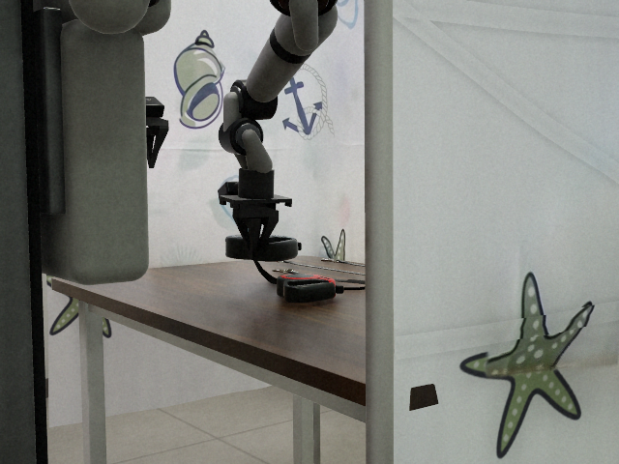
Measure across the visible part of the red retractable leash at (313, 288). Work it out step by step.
Actual size ≈ 10.8 cm
Edge pixels: (276, 288), (344, 288)
Size in the image = 344 - 276 = 68 px
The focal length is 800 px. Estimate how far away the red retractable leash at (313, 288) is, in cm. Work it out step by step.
Distance = focal length * actual size / size in the image = 800 * 10.8 / 68 = 127.1 cm
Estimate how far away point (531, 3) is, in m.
0.798
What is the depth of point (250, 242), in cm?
130.5
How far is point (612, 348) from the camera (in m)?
0.897
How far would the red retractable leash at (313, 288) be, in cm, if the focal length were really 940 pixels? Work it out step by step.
Distance = focal length * actual size / size in the image = 940 * 10.8 / 68 = 149.3 cm
